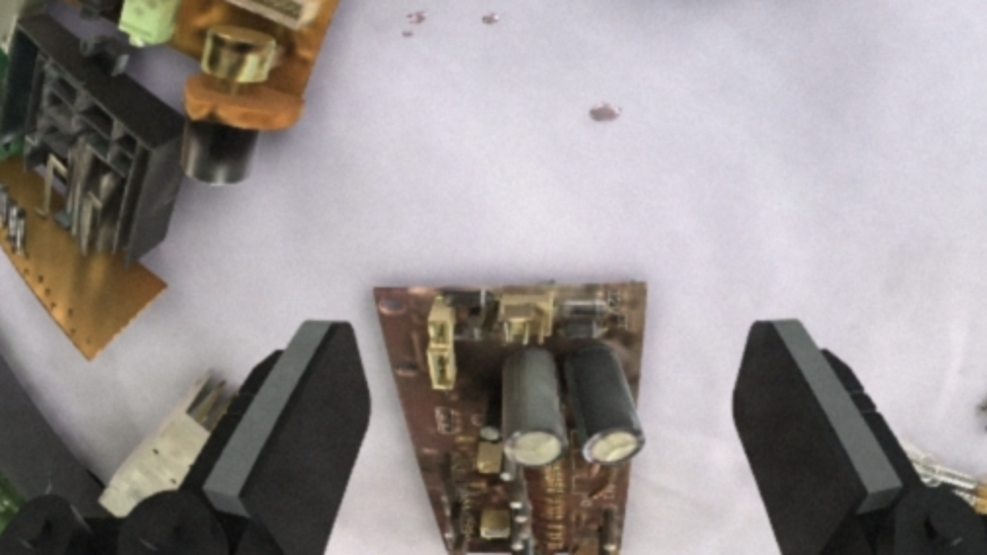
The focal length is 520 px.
If the gripper moves 0.03 m in the direction it points, is it still short of the brown circuit board at pixel (x=493, y=366), or not? Return a boolean.
True
how to center the jaws on pixel (x=802, y=143)? left or right, up or down, how much
Use m. Tell me briefly.
0.067 m right and 0.023 m up in the gripper's frame.
How far must the end effector move forward until its tips are level with the electronic component at pixel (x=88, y=298) in m? Tell me briefly.
Approx. 0.033 m.
What is the forward (approach-axis) distance from the jaw tips to pixel (x=802, y=143) in m? Tell me briefly.
0.060 m in the pointing direction.
